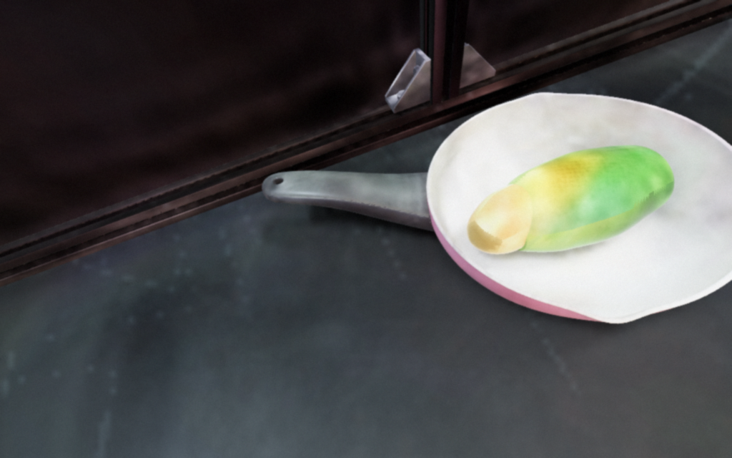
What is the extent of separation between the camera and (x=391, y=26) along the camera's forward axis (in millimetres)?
156

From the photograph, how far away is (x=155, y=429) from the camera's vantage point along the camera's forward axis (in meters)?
0.120

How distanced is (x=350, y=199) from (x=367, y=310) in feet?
0.185

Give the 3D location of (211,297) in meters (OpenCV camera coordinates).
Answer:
(-0.091, 0.040, 0.152)

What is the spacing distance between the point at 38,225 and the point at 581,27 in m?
0.441

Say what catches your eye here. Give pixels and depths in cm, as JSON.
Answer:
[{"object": "green yellow food", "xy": [558, 197], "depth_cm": 10.3}]

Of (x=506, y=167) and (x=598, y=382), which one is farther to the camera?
(x=506, y=167)

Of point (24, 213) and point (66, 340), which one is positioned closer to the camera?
point (66, 340)

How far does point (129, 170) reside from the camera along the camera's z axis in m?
0.180

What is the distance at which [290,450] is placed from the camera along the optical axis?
10.6cm

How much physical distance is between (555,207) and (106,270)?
0.270 m

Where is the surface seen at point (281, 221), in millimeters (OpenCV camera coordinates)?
(-57, -5, 173)

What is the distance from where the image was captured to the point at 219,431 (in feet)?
0.376

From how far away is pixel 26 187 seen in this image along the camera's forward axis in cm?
16.7

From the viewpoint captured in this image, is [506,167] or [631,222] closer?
[631,222]

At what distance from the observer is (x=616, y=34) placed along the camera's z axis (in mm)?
180

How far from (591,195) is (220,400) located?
18.3cm

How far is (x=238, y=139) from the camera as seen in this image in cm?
18.7
